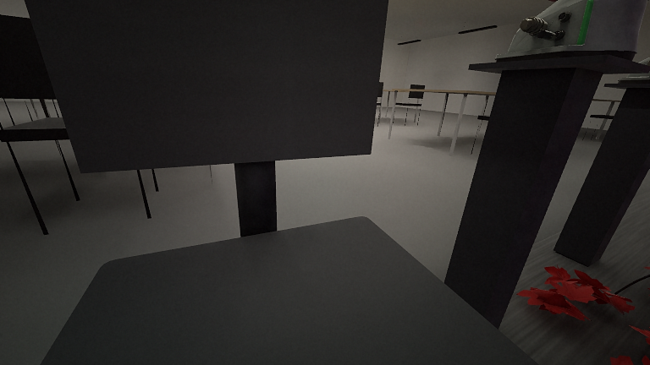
How far would I have to move to get from the point at [632, 357] to the point at [214, 257] in a straight line?
A. 740 millimeters
B. 1188 millimeters
C. 461 millimeters
D. 287 millimeters
-> B.
Estimate how far from the lens the point at [291, 240] is.
A. 812 millimeters
B. 403 millimeters
C. 1637 millimeters
-> B.
Estimate depth: the red maple leaves seen at [584, 292].
A. 1378 millimeters
B. 259 millimeters
C. 452 millimeters
D. 789 millimeters
-> D.
Say the depth of the point at [294, 158].
A. 383 millimeters
B. 179 millimeters
C. 84 millimeters
-> A.
What's the depth to the point at [632, 357]?
A. 357 millimeters
B. 714 millimeters
-> B.
